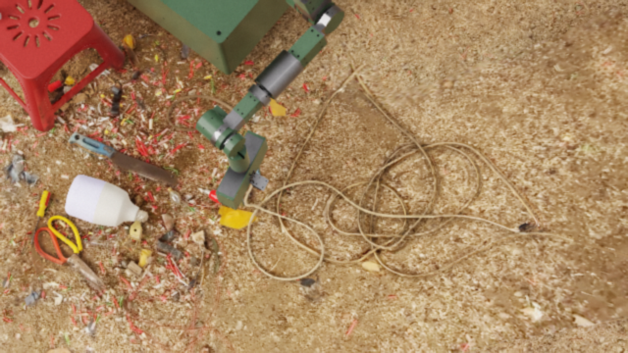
### How far is the knife at (x=159, y=173) from where the picture was taken in feet? Round it. Reply in plain English.
Depth: 15 ft.

### How far is the red plastic stool at (x=44, y=60) from where the picture was taken in feet? Round it. Reply in plain English.
Depth: 14 ft.

### How far is the grey scrap at (x=29, y=179) from where the picture was taken in feet? Round it. Reply in plain English.
Depth: 15 ft.

### How far is the scissors at (x=53, y=233) from where the picture was taken in feet? Round it. Reply in plain English.
Depth: 15 ft.

